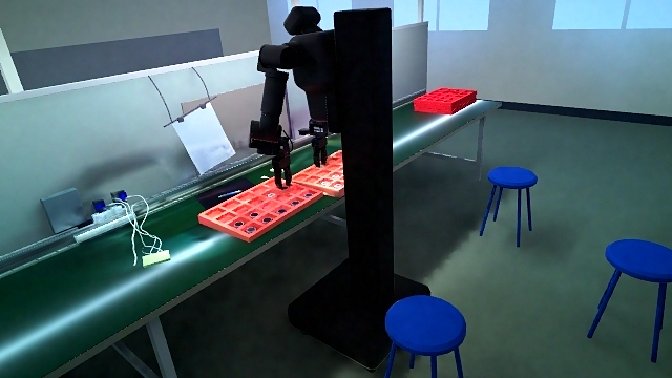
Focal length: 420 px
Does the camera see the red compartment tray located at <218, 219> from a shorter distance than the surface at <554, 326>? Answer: Yes.
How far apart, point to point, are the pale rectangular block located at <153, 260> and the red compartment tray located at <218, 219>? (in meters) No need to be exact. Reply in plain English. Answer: About 0.3 m apart.
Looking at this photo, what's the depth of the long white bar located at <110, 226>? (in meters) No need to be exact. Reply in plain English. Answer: 1.9 m from the camera.
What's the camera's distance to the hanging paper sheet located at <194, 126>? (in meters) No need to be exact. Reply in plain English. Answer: 2.0 m.
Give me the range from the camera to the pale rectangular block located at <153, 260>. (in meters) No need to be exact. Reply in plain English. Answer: Around 1.7 m.
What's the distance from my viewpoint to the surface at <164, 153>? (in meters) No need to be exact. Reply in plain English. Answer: I'd estimate 2.1 m.
